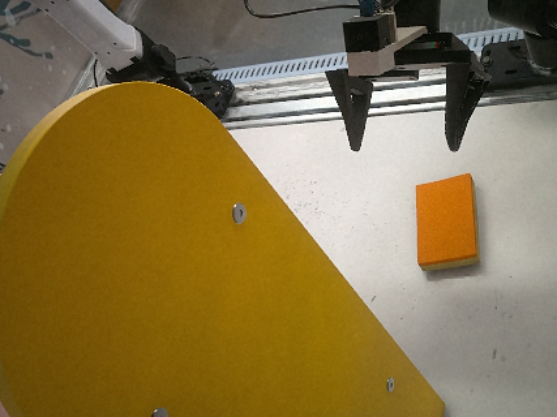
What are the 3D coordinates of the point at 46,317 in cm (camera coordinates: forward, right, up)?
(31.8, -10.0, -4.7)

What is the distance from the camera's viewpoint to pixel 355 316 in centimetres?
56.5

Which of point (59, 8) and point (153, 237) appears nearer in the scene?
point (153, 237)

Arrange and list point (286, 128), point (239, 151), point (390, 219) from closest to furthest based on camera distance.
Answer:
point (239, 151) < point (390, 219) < point (286, 128)

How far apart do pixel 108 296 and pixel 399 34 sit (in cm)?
39.2

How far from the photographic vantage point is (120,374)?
35.5 cm

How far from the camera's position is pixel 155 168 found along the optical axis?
14.83 inches

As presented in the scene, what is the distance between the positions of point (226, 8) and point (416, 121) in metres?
0.551

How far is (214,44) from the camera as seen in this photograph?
1.316 m

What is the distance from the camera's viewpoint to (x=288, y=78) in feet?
3.753

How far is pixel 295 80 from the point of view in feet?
3.725

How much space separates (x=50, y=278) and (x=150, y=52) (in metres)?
0.839

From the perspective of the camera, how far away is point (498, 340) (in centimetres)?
74.5

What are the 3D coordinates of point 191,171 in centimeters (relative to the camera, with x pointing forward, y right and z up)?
(40.0, -4.8, 2.0)

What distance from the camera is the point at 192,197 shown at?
1.316 ft

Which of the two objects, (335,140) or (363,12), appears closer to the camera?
(363,12)

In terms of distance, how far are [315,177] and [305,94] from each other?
0.169m
